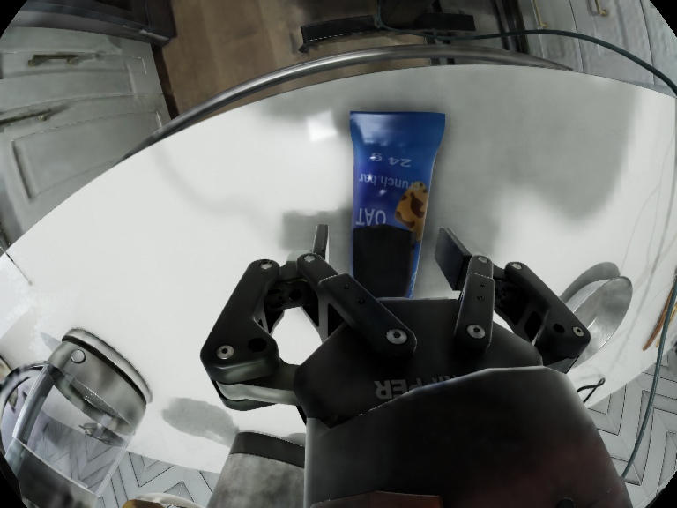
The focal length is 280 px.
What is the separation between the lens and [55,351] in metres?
0.197

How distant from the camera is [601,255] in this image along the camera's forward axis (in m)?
0.185

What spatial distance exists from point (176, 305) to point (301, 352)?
0.383 ft

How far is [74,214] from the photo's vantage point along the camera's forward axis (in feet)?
0.537

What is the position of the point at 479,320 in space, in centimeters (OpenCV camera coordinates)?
(4.5, 2.1, 7.9)

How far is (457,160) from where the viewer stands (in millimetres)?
152

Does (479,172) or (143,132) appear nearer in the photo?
(479,172)

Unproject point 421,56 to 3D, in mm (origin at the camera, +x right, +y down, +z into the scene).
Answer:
(77, -183, 204)

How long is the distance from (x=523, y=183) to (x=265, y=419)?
368 millimetres

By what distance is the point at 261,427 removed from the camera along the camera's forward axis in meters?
0.313

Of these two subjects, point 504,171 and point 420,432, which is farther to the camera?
point 504,171

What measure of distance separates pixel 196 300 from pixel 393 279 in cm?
15.6

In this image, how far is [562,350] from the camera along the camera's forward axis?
7.4cm

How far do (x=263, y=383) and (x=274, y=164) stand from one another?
0.123 metres

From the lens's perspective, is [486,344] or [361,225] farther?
[361,225]

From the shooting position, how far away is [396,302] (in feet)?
0.321

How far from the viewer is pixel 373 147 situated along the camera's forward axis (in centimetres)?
13.9
